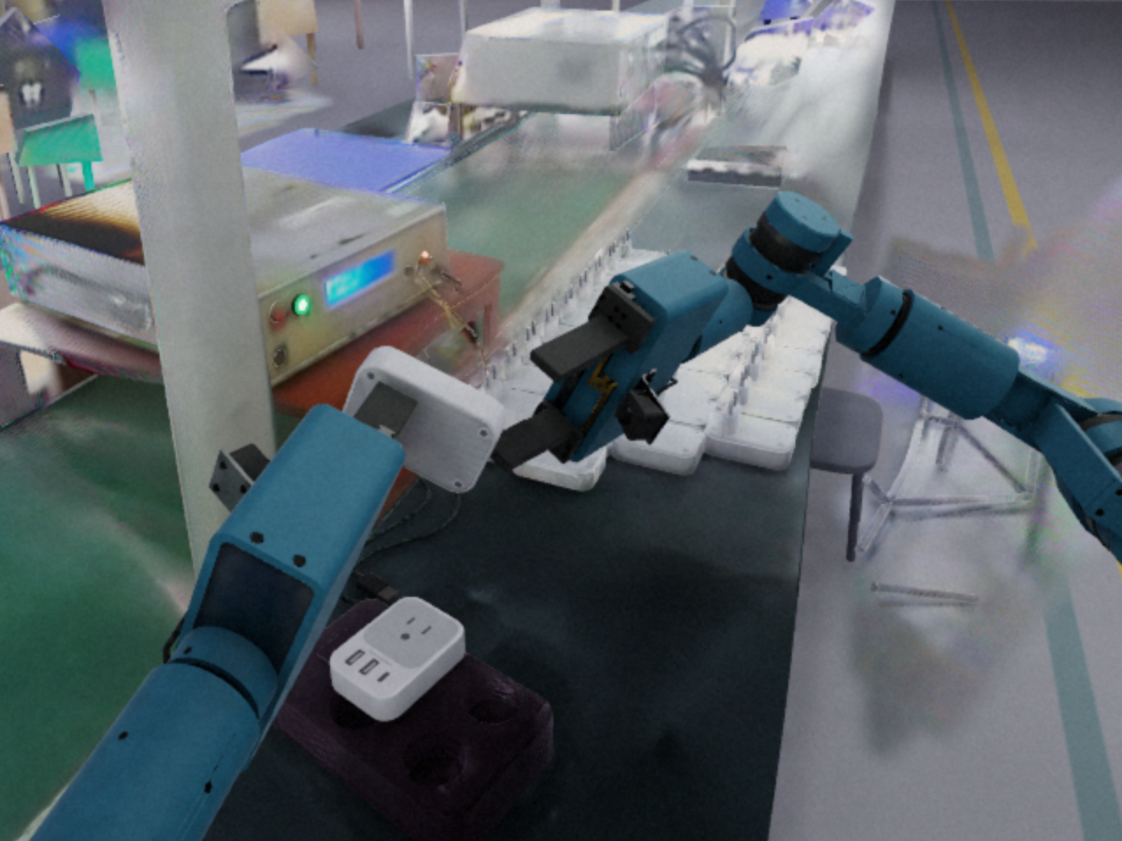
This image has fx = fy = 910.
Input: Estimate the true distance between the grey upright post at (x=174, y=44) and the white adapter at (x=385, y=683).
Output: 16.4 inches.
Input: What's the actual width across the white adapter at (x=385, y=683)?
Output: 2.4 inches.
Input: How much length does the white adapter at (x=385, y=683) have?
Output: 3.4 inches.
